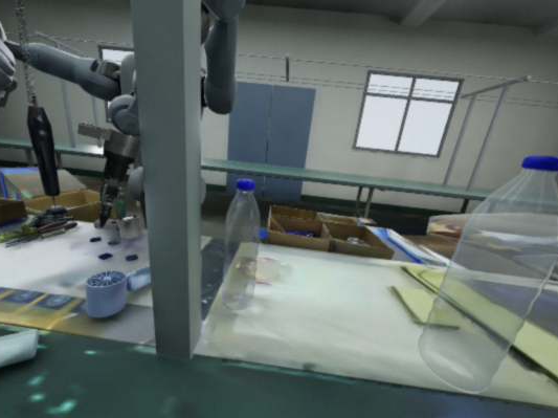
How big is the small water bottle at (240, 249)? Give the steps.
True size: about 21.7 cm
Endpoints: (238, 309), (244, 189)
Apparent size = sqrt((244 - 238)^2 + (309 - 189)^2) = 120 px
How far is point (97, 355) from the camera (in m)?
0.29
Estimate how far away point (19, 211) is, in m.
0.67
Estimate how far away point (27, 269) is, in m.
0.45
